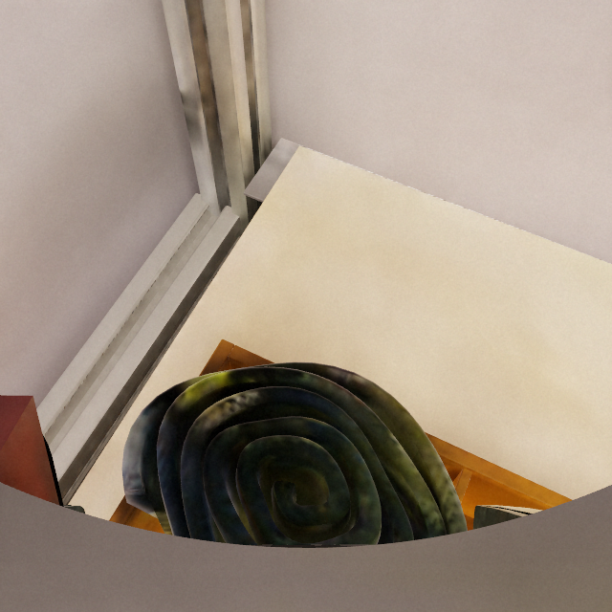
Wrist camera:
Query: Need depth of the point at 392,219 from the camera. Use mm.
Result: 308
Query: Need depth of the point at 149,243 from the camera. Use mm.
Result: 353
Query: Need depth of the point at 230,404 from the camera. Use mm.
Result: 180
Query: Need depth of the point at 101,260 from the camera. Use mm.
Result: 316
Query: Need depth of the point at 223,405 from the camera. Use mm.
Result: 179
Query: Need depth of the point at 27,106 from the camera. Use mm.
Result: 230
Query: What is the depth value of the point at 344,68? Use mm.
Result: 287
